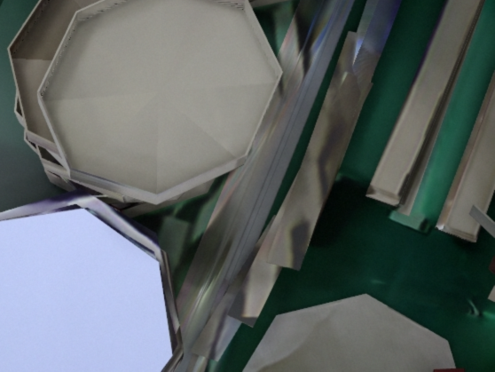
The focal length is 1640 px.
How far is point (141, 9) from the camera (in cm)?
248.1
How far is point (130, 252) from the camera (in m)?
2.479
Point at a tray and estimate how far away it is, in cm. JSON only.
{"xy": [119, 85], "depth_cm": 244.0}
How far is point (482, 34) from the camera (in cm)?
269.1
